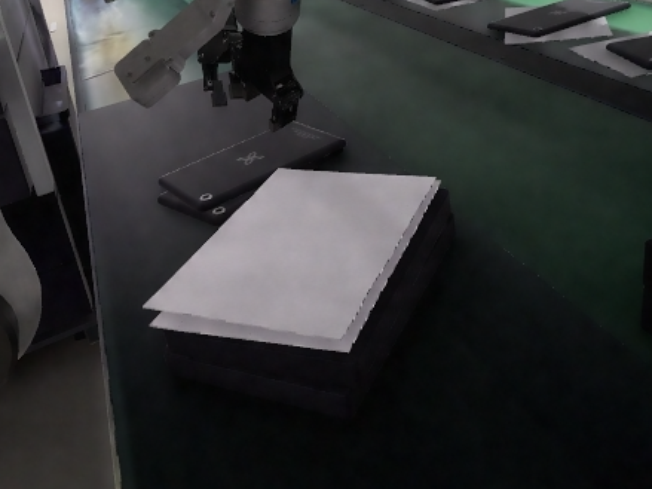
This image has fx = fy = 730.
Prompt: Which has the lower depth value, the spot at (490, 210) or the small tablet at pixel (527, 23)?
Options: the spot at (490, 210) | the small tablet at pixel (527, 23)
Response: the spot at (490, 210)

Prompt: Report the depth value at the white sheet at pixel (299, 278).
Options: 1039 mm | 284 mm | 543 mm | 1986 mm
Response: 543 mm

Prompt: Between the small tablet at pixel (527, 23) and the white sheet at pixel (299, 278), how far is it?
Options: 1606 mm | 891 mm
Response: 891 mm

Prompt: what depth is the spot at (229, 397) at
Options: 546 mm | 290 mm
Response: 546 mm

